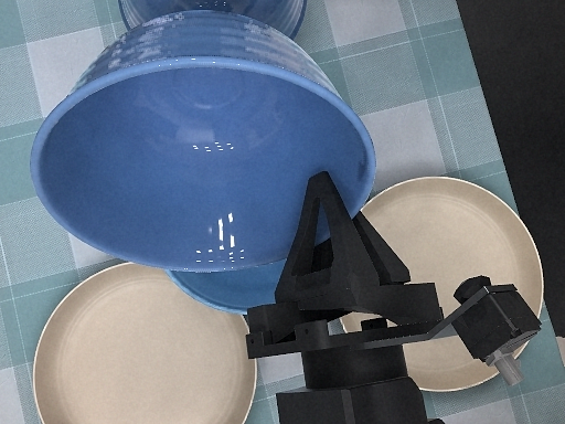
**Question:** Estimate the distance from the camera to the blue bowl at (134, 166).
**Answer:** 33.9 centimeters

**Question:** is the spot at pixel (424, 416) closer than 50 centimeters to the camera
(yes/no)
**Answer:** Yes

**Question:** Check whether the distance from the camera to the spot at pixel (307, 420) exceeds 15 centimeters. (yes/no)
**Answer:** Yes

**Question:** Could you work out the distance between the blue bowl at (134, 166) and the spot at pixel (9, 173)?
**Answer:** 25.7 centimeters

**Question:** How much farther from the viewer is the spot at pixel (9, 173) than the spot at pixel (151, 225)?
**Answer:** 18.7 centimeters

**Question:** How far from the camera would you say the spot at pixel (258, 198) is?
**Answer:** 35.8 centimeters

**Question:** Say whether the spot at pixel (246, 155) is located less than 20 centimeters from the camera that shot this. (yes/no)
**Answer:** No

